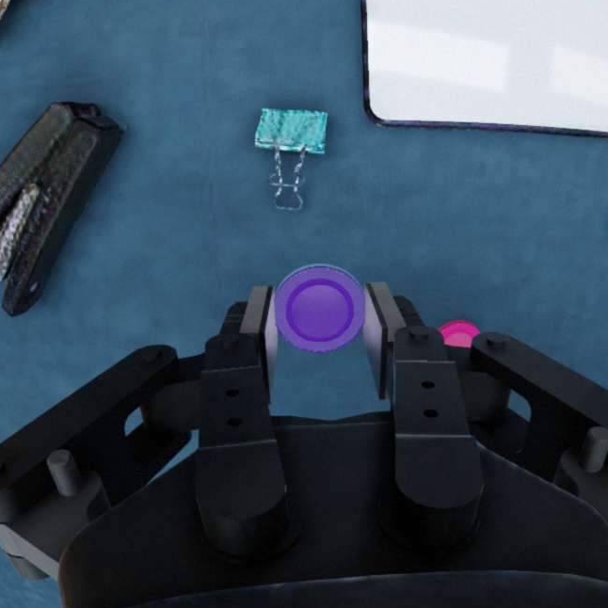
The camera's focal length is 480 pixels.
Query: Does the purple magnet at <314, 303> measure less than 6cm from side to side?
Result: yes
